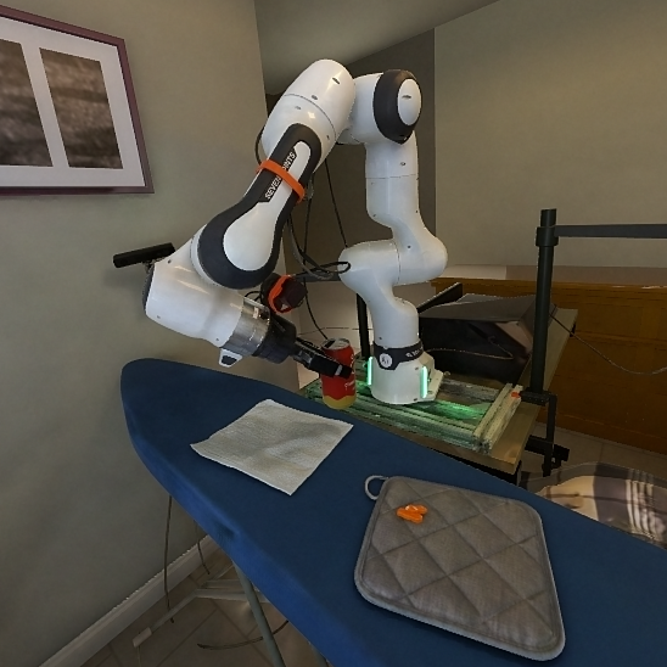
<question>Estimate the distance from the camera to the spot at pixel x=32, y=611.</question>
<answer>107.2 cm</answer>
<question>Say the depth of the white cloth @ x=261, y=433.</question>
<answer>72.8 cm</answer>
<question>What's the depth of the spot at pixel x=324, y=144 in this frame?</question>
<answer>54.7 cm</answer>
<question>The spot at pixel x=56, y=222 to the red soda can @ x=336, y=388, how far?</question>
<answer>92.0 cm</answer>
